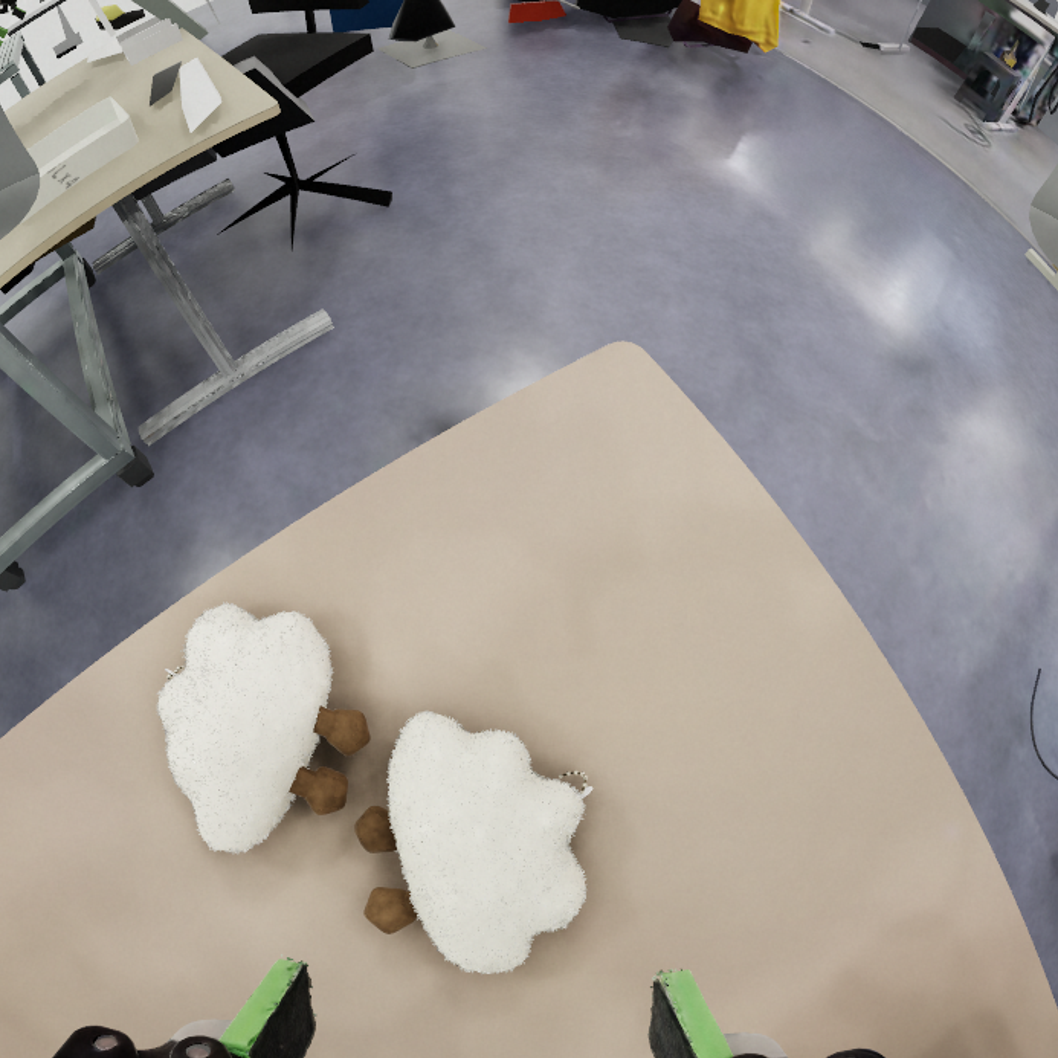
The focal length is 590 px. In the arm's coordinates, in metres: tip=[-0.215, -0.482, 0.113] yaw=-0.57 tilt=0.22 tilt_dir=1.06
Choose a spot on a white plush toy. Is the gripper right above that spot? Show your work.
White plush toy: at (501, 835)
Going straight down, the gripper lands at: (490, 924)
Gap right in the image ≈ 0.004 m
Gap up in the image ≈ 0.033 m
Image right, in the arm's axes = (cos(yaw), sin(yaw)) = (cos(-0.57), sin(-0.57)) = (0.842, -0.540)
Image up, in the arm's axes = (-sin(yaw), cos(yaw)) = (0.540, 0.842)
Move = gap right * image right + gap up * image up = 0.004 * (0.842, -0.540) + 0.033 * (0.540, 0.842) = (0.021, 0.026) m
Target = tip + move = (-0.215, -0.482) + (0.021, 0.026) = (-0.194, -0.456) m
Distance to move = sqrt(0.021^2 + 0.026^2) = 0.033 m
Lined up (within 0.02 m)? 0.033 >= 0.02, so no
